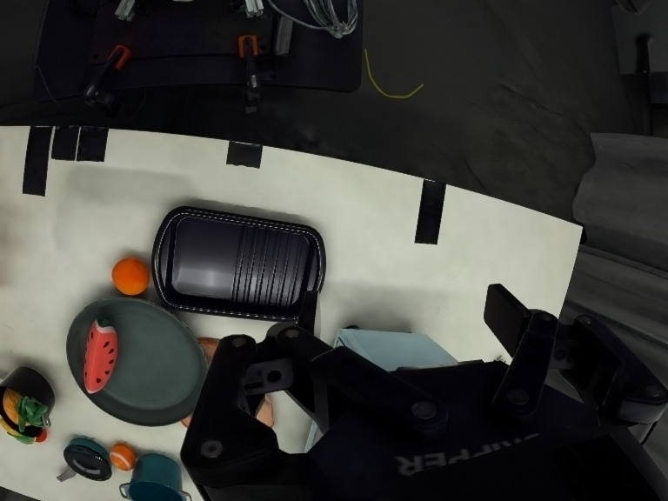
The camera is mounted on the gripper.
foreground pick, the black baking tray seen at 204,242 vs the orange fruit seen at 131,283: The orange fruit
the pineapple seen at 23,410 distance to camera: 318 millimeters
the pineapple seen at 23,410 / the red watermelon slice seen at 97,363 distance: 188 millimeters
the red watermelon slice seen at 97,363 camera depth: 388 millimeters
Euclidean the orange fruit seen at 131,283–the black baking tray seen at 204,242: 125 millimeters
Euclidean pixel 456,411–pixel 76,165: 537 millimeters
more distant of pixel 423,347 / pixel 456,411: Pixel 423,347
